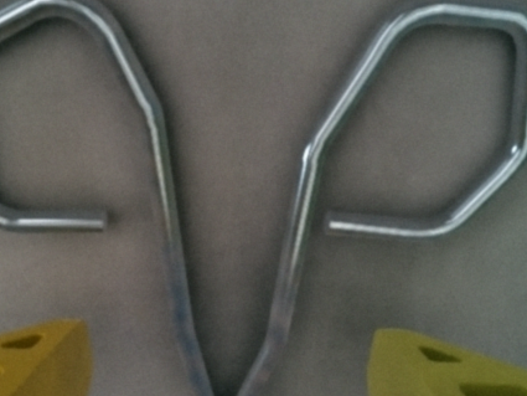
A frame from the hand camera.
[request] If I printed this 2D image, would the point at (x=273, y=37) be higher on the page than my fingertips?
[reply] yes
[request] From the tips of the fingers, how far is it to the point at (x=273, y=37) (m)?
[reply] 0.058 metres
